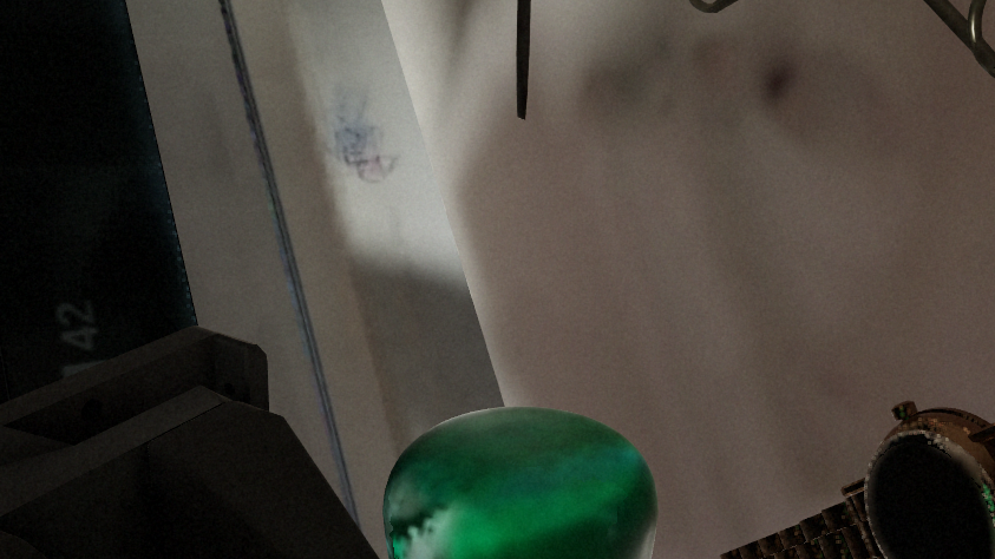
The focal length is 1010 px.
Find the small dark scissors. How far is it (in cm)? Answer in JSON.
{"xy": [988, 61], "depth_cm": 17.9}
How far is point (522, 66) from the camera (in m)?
0.310
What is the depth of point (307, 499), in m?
0.144
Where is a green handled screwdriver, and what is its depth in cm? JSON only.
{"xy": [482, 533], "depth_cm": 8.7}
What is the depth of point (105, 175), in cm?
32.3
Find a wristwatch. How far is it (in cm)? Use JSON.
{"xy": [942, 521], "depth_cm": 19.3}
